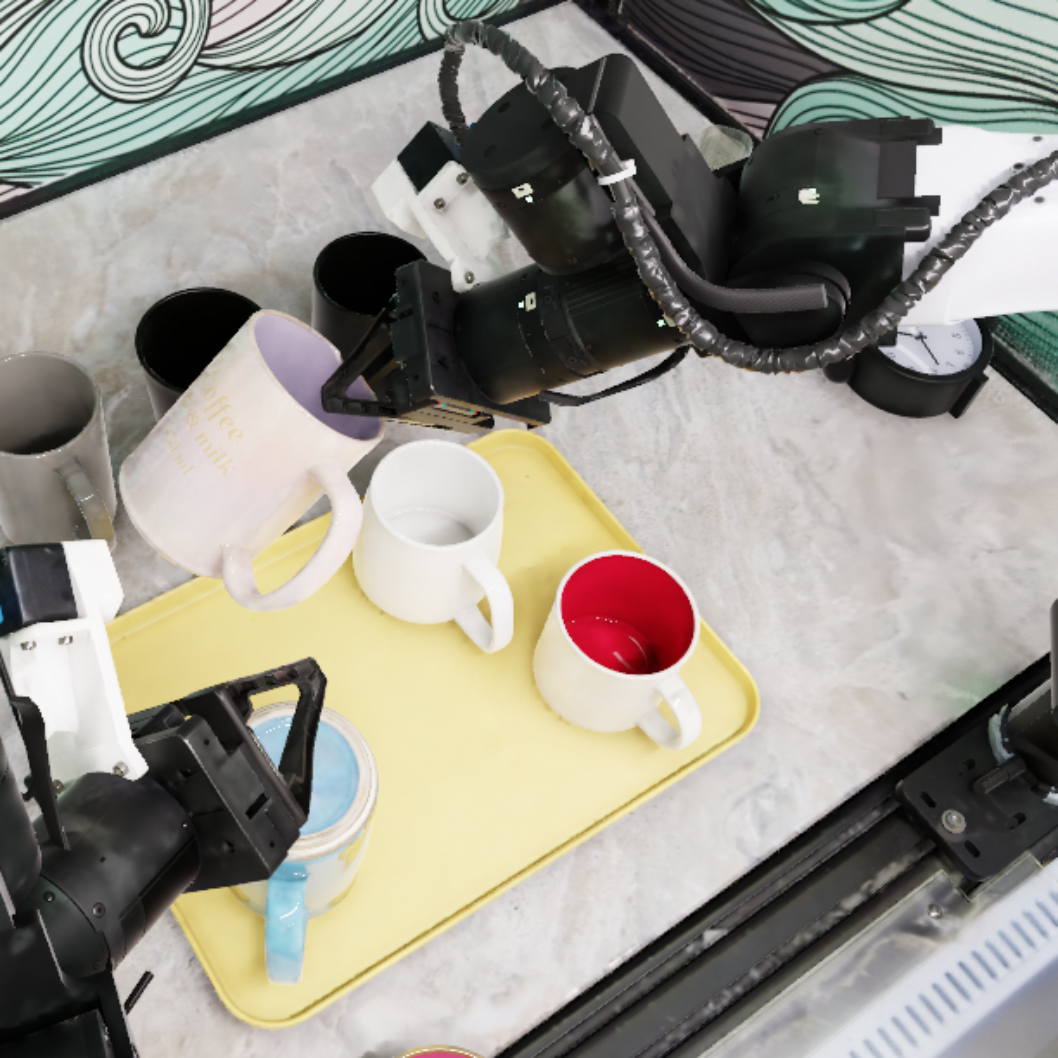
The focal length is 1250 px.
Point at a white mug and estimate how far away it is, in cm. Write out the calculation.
Pixel: (445, 500)
Edge pixels: (419, 441), (436, 622)
Size in pixels = √((436 - 419)² + (622 - 441)²) = 182 px
Actual size ≈ 11.4 cm
Distance from the camera = focal length · actual size / size in pixels = 1250 · 11.4 / 182 = 78.3 cm
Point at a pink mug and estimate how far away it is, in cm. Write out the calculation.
Pixel: (239, 438)
Edge pixels: (183, 394), (354, 543)
Size in pixels = √((354 - 183)² + (543 - 394)²) = 227 px
Actual size ≈ 11.4 cm
Distance from the camera = focal length · actual size / size in pixels = 1250 · 11.4 / 227 = 62.8 cm
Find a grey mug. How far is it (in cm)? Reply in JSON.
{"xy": [49, 469], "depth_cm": 73.4}
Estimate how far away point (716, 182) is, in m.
0.516
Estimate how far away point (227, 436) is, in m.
0.592
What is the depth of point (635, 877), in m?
0.729
